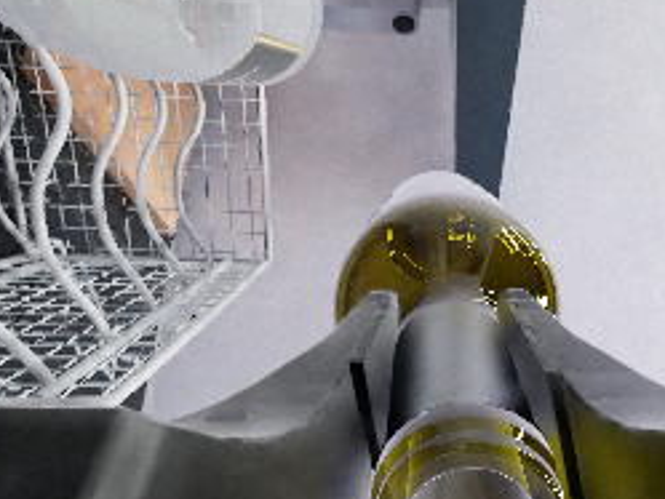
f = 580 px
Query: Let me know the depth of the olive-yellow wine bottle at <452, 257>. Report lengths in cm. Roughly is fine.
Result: approximately 15 centimeters
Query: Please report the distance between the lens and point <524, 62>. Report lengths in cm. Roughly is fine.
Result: approximately 70 centimeters
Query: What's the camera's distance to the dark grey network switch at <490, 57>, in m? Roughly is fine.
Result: approximately 0.38 meters
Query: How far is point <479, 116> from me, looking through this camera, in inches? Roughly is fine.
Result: approximately 17 inches
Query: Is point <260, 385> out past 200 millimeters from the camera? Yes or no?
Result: no
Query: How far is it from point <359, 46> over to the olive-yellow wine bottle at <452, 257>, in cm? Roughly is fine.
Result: approximately 63 centimeters
